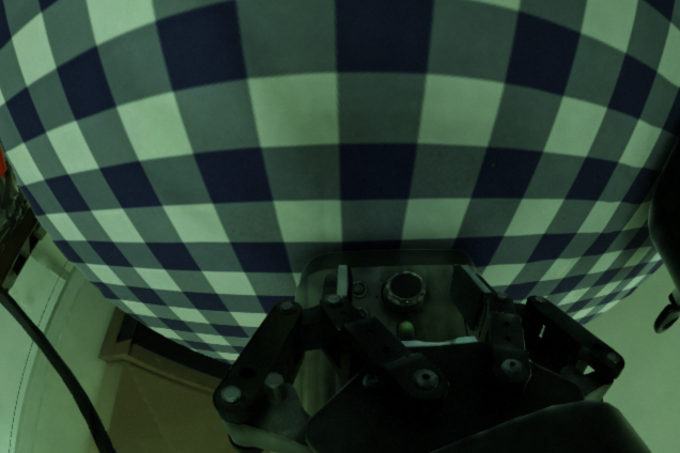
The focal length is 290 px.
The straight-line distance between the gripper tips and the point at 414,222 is 46 millimeters.
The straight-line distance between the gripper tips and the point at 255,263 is 125 millimeters.
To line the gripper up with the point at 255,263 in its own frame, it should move 108 millimeters to the left and 18 millimeters down.
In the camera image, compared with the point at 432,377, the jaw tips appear higher.
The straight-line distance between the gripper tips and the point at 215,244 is 143 millimeters.
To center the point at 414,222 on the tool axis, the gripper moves 14 millimeters to the right and 22 millimeters up.
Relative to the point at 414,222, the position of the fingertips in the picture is lower.
